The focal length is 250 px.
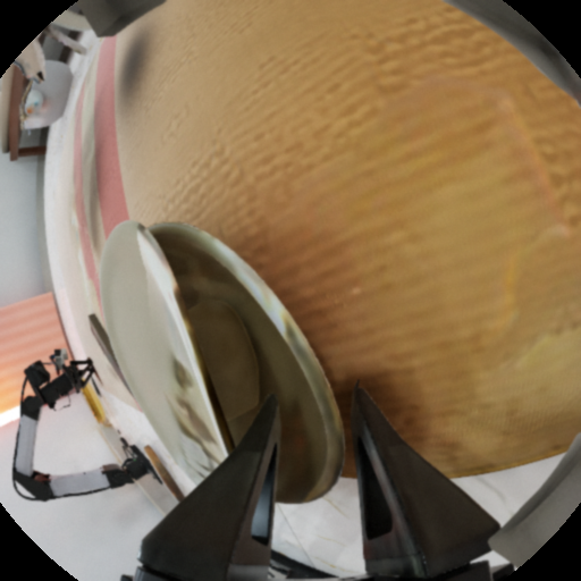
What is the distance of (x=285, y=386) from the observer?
12.1 cm

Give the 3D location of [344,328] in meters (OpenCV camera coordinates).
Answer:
(0.022, 0.015, 0.097)

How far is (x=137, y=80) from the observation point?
5.56 inches

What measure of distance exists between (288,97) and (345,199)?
2.07 inches

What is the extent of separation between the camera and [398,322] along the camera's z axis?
84 mm

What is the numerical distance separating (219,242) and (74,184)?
1.664ft

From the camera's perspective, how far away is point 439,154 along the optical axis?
0.204 feet

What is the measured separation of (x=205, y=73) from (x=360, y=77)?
97 mm

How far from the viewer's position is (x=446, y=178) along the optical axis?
0.208 ft

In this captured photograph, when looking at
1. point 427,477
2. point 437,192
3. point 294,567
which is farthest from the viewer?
point 294,567

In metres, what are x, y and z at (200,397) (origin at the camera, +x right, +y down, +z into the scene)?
(-0.031, 0.037, 0.077)

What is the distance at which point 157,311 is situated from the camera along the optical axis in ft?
0.273

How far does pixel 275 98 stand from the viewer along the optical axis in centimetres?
8.5

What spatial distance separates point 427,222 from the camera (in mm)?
71

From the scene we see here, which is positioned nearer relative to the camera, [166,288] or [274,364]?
[166,288]

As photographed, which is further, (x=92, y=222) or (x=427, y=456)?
(x=92, y=222)

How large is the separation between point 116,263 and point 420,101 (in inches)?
5.64

